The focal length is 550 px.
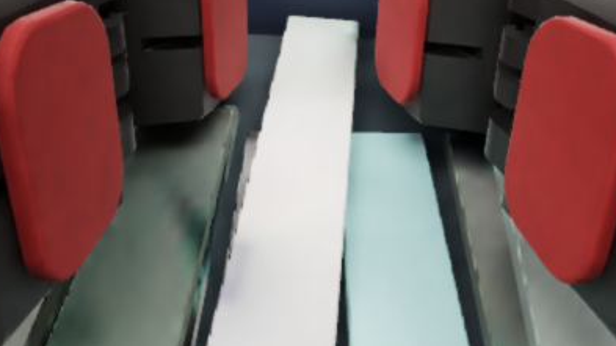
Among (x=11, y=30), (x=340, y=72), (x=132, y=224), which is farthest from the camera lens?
(x=340, y=72)

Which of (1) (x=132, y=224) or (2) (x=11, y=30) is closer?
(2) (x=11, y=30)

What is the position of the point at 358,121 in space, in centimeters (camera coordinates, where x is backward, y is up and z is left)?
(-16.4, 1.6, -1.5)

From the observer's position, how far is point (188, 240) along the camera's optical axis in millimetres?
123

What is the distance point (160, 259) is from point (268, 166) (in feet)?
0.112

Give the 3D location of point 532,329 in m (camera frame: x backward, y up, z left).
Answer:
(-0.111, -0.031, -0.045)

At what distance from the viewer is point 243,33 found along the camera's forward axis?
0.147 metres

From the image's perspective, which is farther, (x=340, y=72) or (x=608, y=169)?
(x=340, y=72)

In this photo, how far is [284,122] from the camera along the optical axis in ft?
0.485

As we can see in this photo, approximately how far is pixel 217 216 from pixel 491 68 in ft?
0.240

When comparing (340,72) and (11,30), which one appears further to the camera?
(340,72)

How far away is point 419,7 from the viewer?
12.0cm

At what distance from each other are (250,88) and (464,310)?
0.305ft

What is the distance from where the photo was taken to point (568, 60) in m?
0.070

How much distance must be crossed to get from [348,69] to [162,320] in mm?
90

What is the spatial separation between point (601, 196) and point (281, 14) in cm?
14.3

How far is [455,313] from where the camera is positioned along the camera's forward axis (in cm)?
11.7

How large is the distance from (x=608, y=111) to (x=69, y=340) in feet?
0.326

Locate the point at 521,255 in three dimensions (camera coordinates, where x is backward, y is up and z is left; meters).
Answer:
(-0.121, -0.018, -0.047)

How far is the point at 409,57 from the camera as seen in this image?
12.7cm

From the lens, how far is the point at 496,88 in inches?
4.47

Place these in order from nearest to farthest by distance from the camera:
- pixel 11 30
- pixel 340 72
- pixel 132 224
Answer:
pixel 11 30
pixel 132 224
pixel 340 72

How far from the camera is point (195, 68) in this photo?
12.4 centimetres
